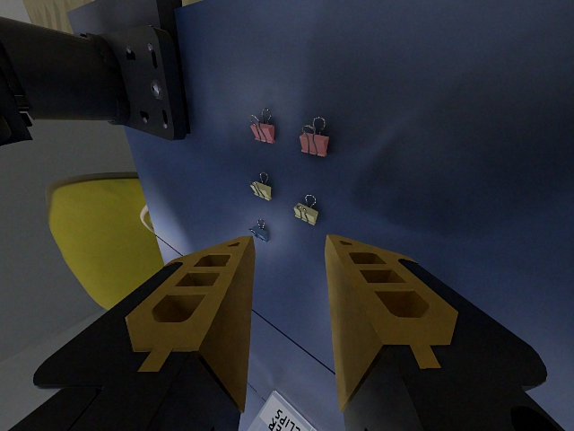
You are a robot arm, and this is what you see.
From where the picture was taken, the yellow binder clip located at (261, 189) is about 5.3 in away.
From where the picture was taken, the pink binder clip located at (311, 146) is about 4.1 in away.
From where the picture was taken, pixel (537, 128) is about 2.5 in away.
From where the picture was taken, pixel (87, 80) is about 5.9 in away.
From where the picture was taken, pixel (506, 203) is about 2.9 in away.
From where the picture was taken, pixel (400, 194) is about 3.6 in away.
